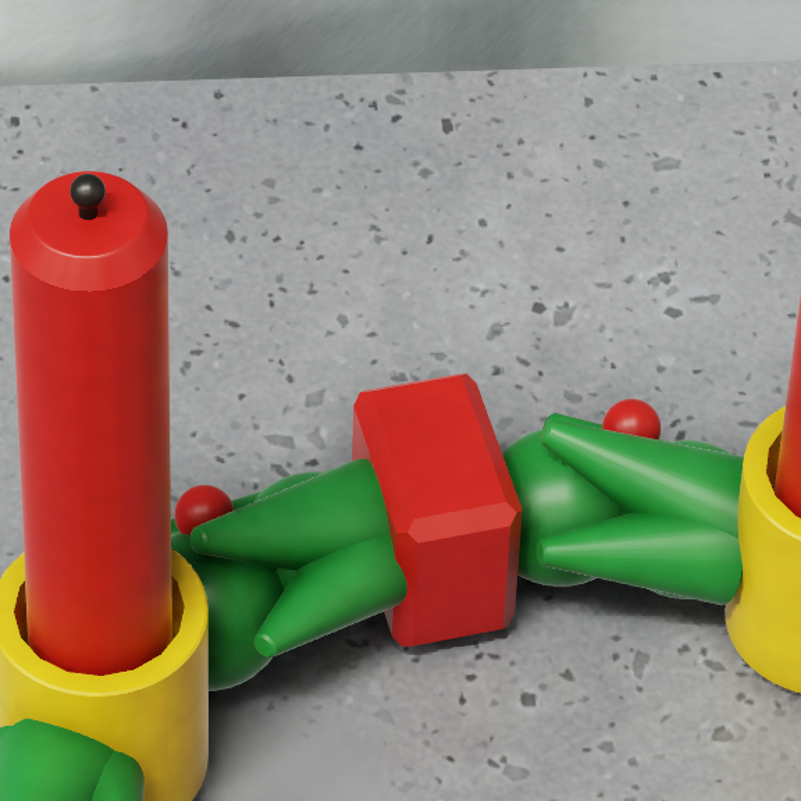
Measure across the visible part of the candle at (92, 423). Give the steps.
True span ≈ 1.6 cm
Edge pixels: (18, 424), (169, 422)
Span in pixels = √((169 - 18)² + (424 - 422)²) = 151 px
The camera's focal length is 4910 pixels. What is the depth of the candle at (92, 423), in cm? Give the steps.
Depth = focal length × true span / span in pixels = 4910 × 1.6 / 151 = 52.0 cm
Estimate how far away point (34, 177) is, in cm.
62.7
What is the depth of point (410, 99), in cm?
64.1
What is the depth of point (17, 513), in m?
0.590
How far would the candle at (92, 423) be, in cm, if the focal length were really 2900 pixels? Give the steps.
Depth = focal length × true span / span in pixels = 2900 × 1.6 / 151 = 30.7 cm
